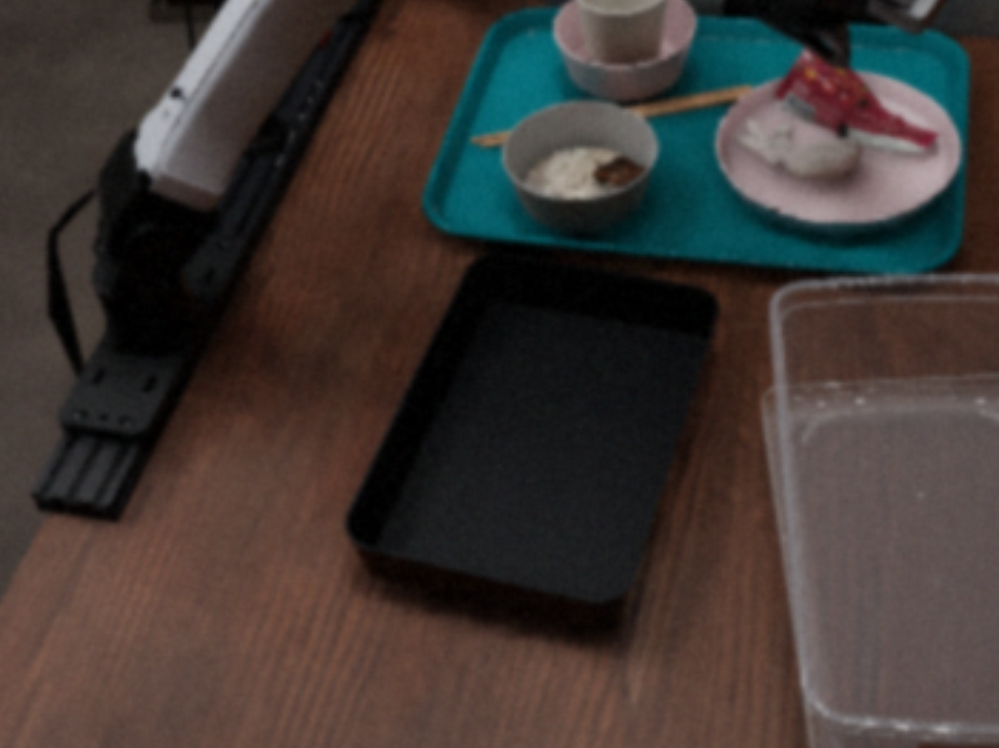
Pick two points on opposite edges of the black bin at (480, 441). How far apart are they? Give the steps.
Physical size ≈ 18.6 cm
Edge pixels: (405, 389), (670, 474)
Size in the image = sqrt((670 - 405)^2 + (474 - 389)^2) = 278 px
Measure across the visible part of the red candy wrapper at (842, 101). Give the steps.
Physical size ≈ 12.7 cm
Edge pixels: (788, 74), (930, 145)
Size in the image = sqrt((930 - 788)^2 + (145 - 74)^2) = 159 px
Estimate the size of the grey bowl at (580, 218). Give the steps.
Physical size ≈ 11.5 cm
Edge pixels: (505, 167), (652, 167)
Size in the image = 652 - 505 = 147 px
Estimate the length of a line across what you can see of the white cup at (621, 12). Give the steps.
Physical size ≈ 6.9 cm
Edge pixels: (579, 12), (664, 12)
Size in the image = 664 - 579 = 85 px
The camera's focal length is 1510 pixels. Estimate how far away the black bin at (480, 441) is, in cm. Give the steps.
Depth = focal length * physical size / size in the image = 1510 * 18.6 / 278 = 101.0 cm
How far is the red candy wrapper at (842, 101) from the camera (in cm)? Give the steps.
Depth = focal length * physical size / size in the image = 1510 * 12.7 / 159 = 120.6 cm
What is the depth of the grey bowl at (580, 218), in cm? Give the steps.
Depth = focal length * physical size / size in the image = 1510 * 11.5 / 147 = 118.1 cm
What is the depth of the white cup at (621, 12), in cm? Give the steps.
Depth = focal length * physical size / size in the image = 1510 * 6.9 / 85 = 122.6 cm
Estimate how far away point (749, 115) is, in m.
1.234
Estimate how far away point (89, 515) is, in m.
1.025
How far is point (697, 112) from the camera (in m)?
1.256
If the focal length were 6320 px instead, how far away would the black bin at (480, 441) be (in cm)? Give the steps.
Depth = focal length * physical size / size in the image = 6320 * 18.6 / 278 = 422.8 cm
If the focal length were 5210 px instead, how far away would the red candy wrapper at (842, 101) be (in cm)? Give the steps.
Depth = focal length * physical size / size in the image = 5210 * 12.7 / 159 = 416.1 cm
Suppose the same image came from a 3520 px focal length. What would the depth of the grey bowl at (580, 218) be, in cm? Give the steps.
Depth = focal length * physical size / size in the image = 3520 * 11.5 / 147 = 275.4 cm
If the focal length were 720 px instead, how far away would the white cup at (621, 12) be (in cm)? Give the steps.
Depth = focal length * physical size / size in the image = 720 * 6.9 / 85 = 58.4 cm
